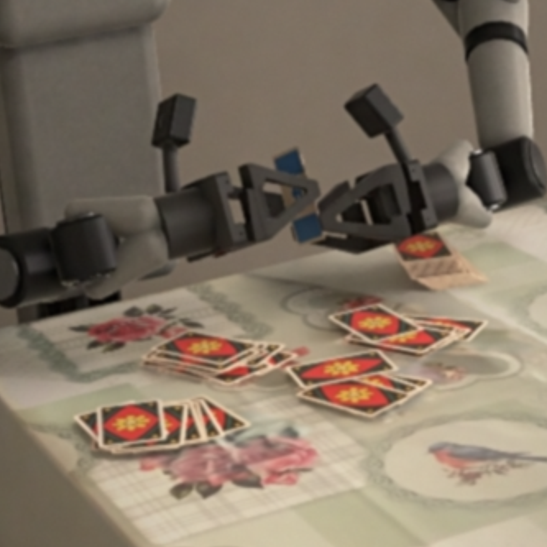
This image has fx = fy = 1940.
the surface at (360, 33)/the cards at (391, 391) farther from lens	the surface at (360, 33)
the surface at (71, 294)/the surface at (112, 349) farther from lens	the surface at (71, 294)
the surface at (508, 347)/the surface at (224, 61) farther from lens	the surface at (224, 61)
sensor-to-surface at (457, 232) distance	6.6 feet
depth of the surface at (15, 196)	6.6 feet
